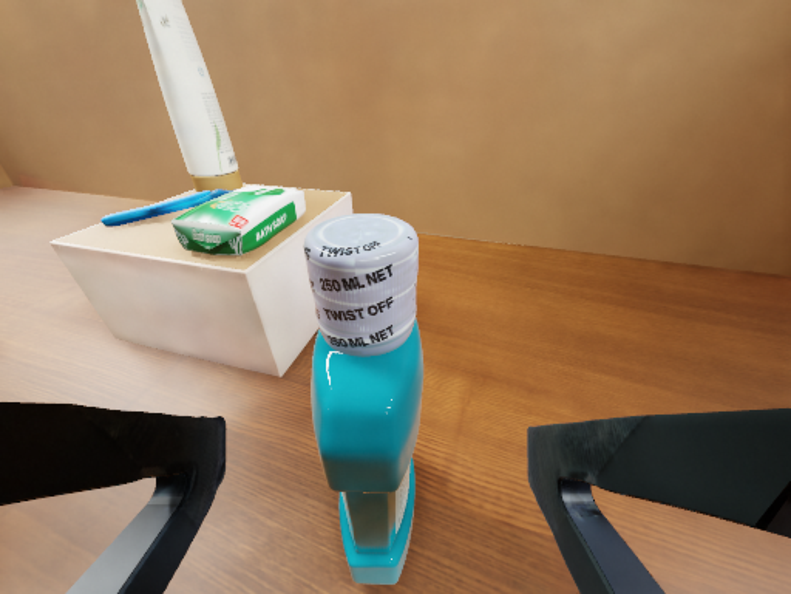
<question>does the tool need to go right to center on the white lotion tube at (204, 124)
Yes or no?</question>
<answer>no</answer>
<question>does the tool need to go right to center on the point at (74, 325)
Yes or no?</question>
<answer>no</answer>
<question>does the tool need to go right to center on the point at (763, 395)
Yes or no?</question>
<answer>yes</answer>
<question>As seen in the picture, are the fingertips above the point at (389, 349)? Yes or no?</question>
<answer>no</answer>
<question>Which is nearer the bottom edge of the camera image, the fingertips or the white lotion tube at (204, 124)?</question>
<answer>the fingertips</answer>
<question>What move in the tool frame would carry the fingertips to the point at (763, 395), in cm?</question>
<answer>right by 29.8 cm; down by 3.9 cm; forward by 17.6 cm</answer>
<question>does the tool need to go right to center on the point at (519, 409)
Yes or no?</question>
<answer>yes</answer>
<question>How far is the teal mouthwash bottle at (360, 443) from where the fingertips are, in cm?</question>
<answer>about 1.2 cm</answer>
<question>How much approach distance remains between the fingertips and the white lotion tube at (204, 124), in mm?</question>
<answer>about 216 mm</answer>
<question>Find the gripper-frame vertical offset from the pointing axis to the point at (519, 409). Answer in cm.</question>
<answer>down by 4.6 cm</answer>
